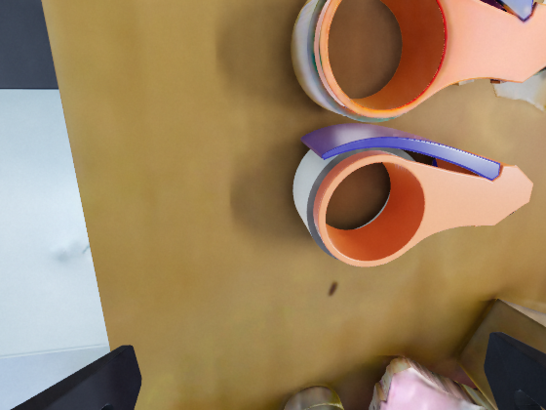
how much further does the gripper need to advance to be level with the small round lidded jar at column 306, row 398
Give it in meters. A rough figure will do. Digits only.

0.17

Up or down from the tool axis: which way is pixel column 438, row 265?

down

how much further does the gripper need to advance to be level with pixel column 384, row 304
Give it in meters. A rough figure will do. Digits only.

0.20

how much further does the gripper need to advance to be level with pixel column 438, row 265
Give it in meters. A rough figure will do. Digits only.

0.21

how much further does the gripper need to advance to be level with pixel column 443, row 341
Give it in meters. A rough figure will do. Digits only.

0.21

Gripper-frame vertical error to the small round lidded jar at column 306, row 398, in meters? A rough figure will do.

down: 0.21

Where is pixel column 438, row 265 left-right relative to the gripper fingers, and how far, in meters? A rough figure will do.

right: 0.12

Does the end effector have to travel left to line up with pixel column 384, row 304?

no

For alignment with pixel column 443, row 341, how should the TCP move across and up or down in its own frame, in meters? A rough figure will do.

right: 0.14; down: 0.19

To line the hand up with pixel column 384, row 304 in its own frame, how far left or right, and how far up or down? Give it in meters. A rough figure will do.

right: 0.07; down: 0.13

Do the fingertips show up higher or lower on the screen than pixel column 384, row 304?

lower

